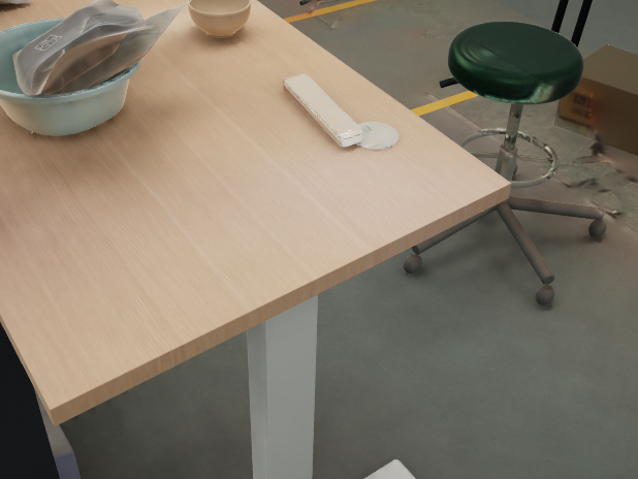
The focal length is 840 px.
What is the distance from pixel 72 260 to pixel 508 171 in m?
1.316

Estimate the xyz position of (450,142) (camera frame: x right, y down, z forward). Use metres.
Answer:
(0.177, -0.130, 1.125)

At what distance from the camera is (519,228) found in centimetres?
200.1

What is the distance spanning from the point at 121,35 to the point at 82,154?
0.608ft

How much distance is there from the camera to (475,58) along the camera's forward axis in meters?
1.744

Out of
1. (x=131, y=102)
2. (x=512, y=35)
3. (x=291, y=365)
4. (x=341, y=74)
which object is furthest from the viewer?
(x=512, y=35)

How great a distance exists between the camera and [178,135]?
3.677 ft

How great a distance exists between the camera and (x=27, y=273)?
906 millimetres

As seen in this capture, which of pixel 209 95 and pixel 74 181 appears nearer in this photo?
pixel 74 181

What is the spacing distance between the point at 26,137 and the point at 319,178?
392 millimetres

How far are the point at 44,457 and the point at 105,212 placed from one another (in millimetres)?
454

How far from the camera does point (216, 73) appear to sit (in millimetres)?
1254

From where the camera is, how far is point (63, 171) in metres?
1.050

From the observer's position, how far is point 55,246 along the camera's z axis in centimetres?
94.1

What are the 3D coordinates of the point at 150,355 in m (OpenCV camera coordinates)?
(-0.164, 0.113, 0.819)

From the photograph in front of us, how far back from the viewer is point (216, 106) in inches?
46.48

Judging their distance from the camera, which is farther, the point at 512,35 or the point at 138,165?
the point at 512,35
